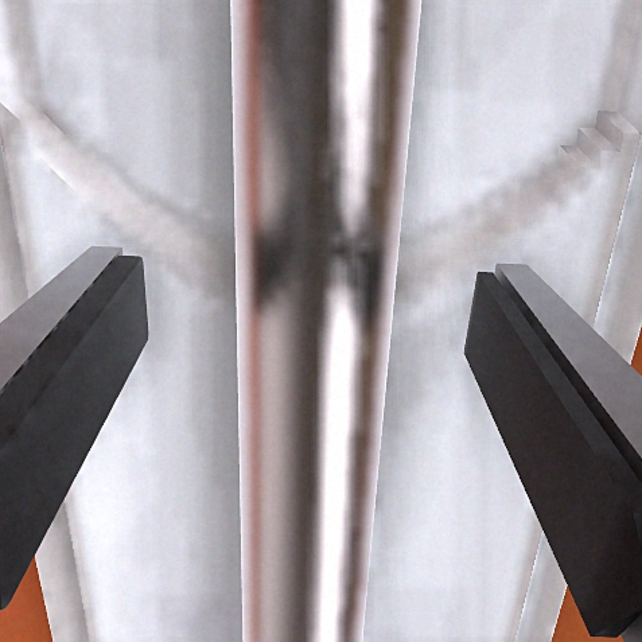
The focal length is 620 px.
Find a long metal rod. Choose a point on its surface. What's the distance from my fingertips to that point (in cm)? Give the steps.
Where the fingertips would meet: at (307, 304), depth ≈ 8.4 cm
Long metal rod: at (303, 62), depth ≈ 6.5 cm
Ahead = object depth - fingertip depth = 6.5 - 8.4 = -1.9 cm
Right of the fingertips ≈ 0.0 cm
Down from the fingertips ≈ -2.5 cm
Straight-line distance = √(ahead² + right² + down²) = √((-1.9)² + 0.0² + (-2.5)²) = 3.1 cm
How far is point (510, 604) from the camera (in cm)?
12.9
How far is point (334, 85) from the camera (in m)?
0.066
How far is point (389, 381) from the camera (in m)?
0.105
